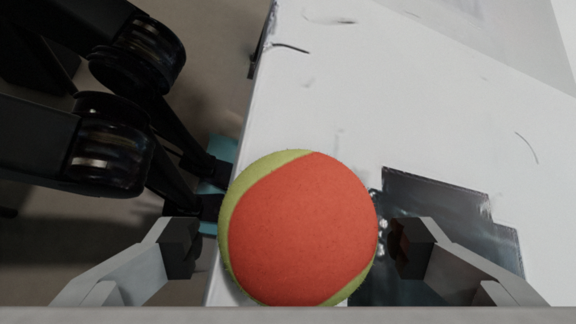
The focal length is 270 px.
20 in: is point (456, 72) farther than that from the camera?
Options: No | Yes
No
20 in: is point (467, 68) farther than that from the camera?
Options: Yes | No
No
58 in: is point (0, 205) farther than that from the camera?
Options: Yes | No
No
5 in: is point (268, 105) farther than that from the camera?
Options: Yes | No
Yes
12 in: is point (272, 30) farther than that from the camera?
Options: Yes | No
No
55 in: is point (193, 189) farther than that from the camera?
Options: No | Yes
No
